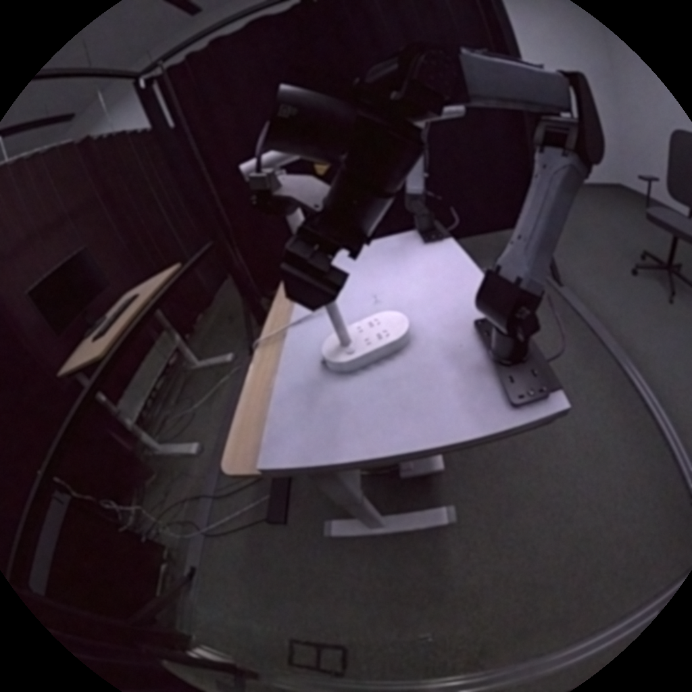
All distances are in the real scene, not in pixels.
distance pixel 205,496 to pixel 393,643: 39 inches.
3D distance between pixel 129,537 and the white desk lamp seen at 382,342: 49 inches.
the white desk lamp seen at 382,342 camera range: 20 inches.
